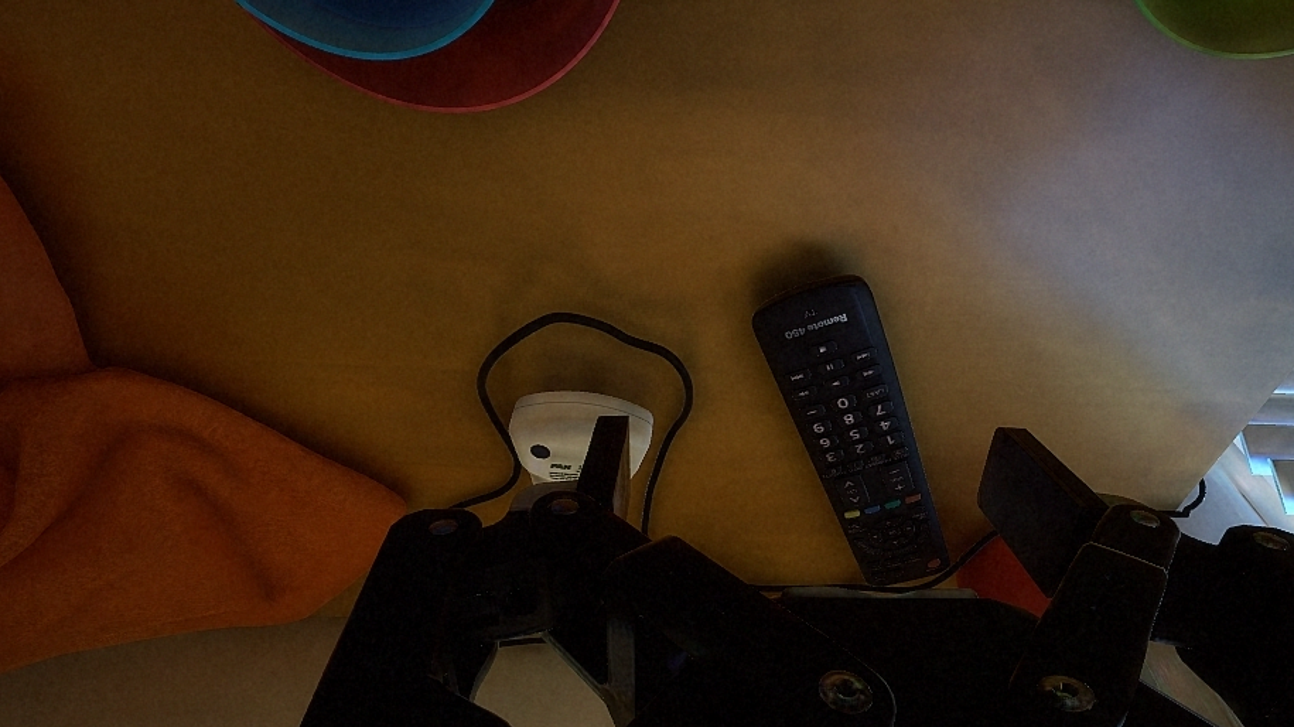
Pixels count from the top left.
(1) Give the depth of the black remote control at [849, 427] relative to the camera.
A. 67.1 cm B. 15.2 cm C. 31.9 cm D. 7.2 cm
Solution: C
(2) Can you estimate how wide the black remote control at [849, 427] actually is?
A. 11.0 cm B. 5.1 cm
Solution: B
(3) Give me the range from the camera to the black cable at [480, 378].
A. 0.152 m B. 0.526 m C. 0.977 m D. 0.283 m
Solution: D
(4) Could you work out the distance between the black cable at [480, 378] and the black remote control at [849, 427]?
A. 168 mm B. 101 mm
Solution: A
